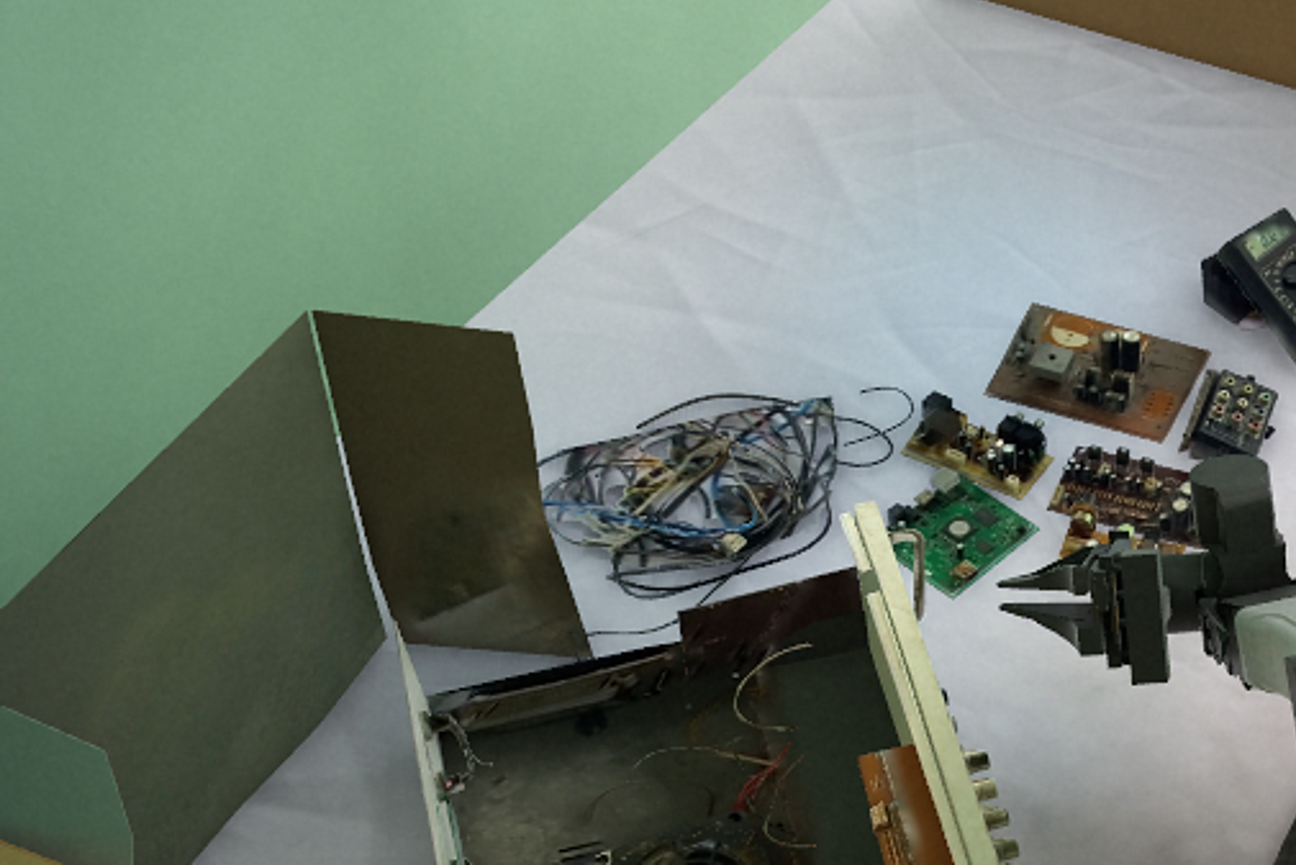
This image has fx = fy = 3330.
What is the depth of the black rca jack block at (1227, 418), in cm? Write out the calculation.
Real size ≈ 6.7 cm
Endpoints: (1193, 407), (1272, 434)
Size in pixels = √((1272 − 1193)² + (434 − 407)²) = 83 px
Depth = focal length × real size ÷ size in pixels = 3330 × 6.7 ÷ 83 = 268.8 cm
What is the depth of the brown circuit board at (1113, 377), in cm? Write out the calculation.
Real size ≈ 15.8 cm
Endpoints: (1009, 349), (1187, 397)
Size in pixels = √((1187 − 1009)² + (397 − 349)²) = 184 px
Depth = focal length × real size ÷ size in pixels = 3330 × 15.8 ÷ 184 = 285.9 cm
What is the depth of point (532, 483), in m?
2.397
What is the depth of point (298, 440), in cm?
236.3
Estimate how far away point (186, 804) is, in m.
2.367
